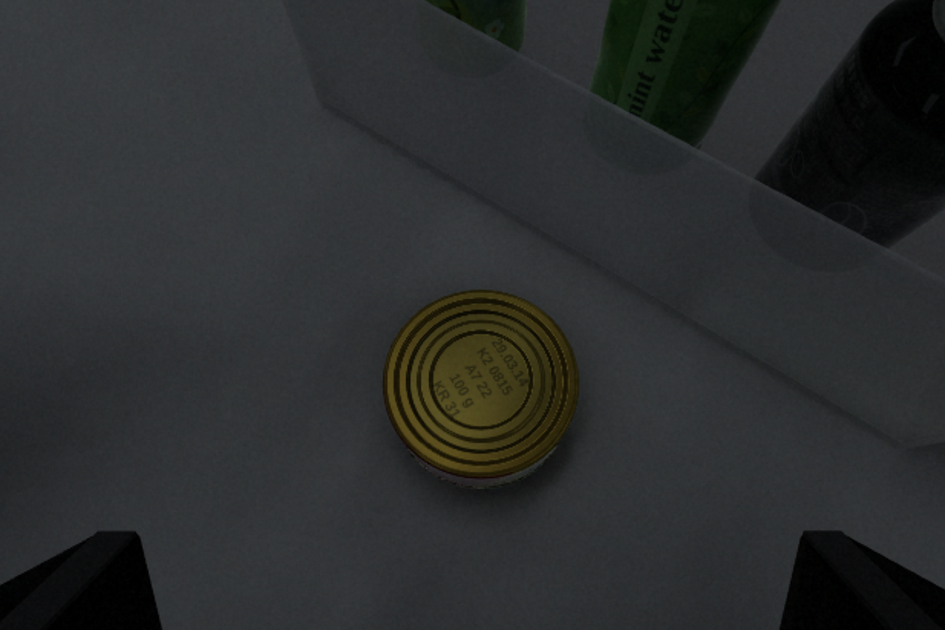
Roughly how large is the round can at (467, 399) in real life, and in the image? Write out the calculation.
Actual span: about 7.4 cm
Edges: (412, 455), (550, 317)
Span in pixels = sqrt((550 - 412)^2 + (455 - 317)^2) = 195 px
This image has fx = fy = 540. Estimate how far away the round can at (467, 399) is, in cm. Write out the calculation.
Distance = focal length * actual span / span in pixels = 540 * 7.4 / 195 = 20.5 cm
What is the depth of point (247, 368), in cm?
23.8
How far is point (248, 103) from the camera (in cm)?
28.6
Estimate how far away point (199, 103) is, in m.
0.286
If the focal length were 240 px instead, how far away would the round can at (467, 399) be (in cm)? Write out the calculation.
Distance = focal length * actual span / span in pixels = 240 * 7.4 / 195 = 9.1 cm
